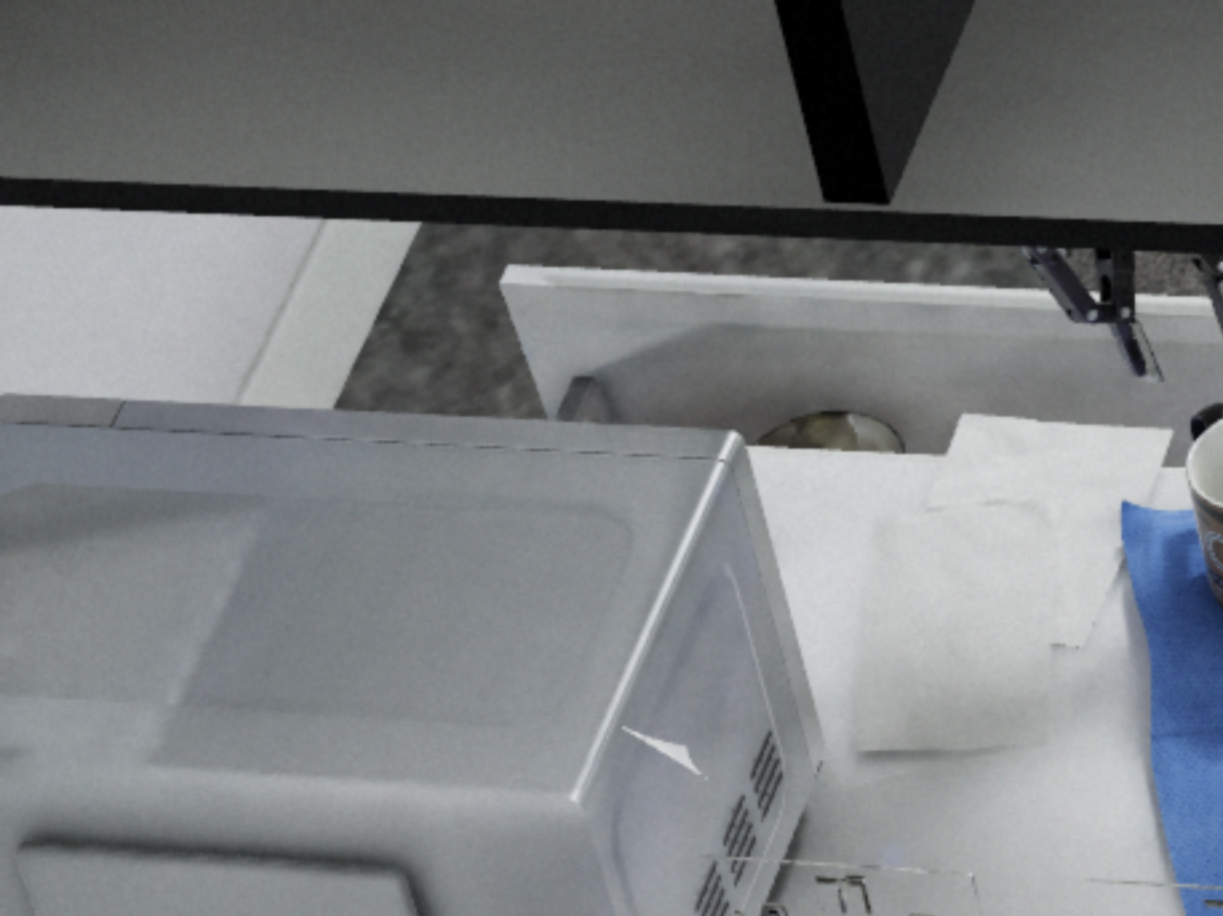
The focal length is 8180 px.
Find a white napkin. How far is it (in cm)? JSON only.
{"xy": [951, 639], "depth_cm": 456.7}
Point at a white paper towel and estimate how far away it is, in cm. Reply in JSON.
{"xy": [970, 479], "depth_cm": 465.9}
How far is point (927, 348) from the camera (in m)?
4.902
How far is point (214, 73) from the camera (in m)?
3.921
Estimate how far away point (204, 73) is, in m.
3.923
